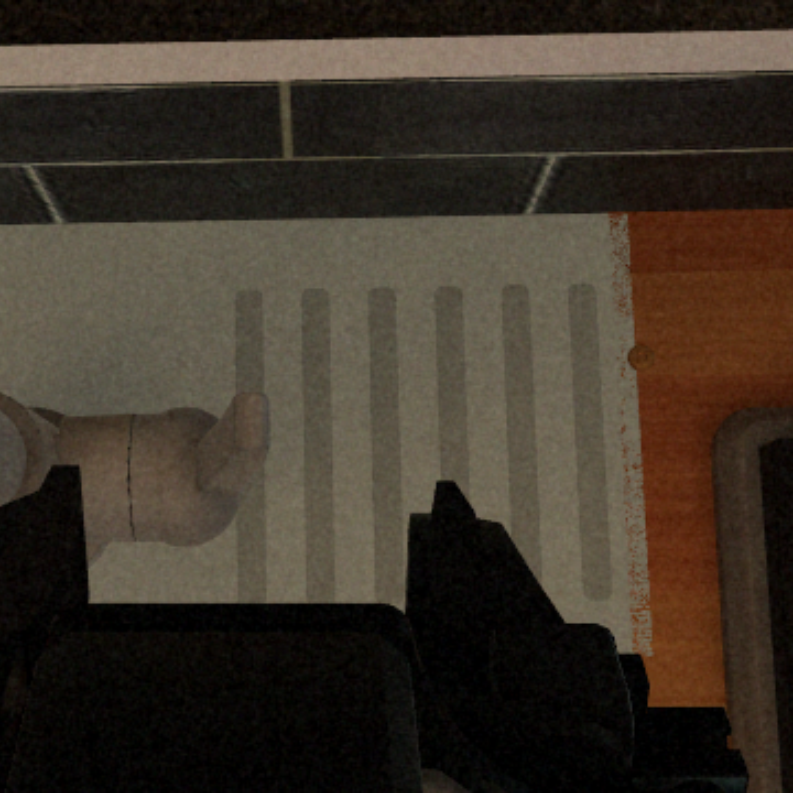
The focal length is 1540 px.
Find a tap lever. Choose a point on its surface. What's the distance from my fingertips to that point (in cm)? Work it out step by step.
Where the fingertips would meet: at (243, 546), depth ≈ 19.2 cm
Tap lever: at (186, 479), depth ≈ 35.3 cm
Forward = object depth - fingertip depth = 35.3 - 19.2 = 16.1 cm
Right of the fingertips ≈ -1.9 cm
Down from the fingertips ≈ 0.0 cm
Distance = √(forward² + right² + down²) = √(16.1² + (-1.9)² + 0.0²) = 16.2 cm
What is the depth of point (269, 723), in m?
0.107
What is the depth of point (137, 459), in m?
0.355
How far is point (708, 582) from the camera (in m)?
0.404
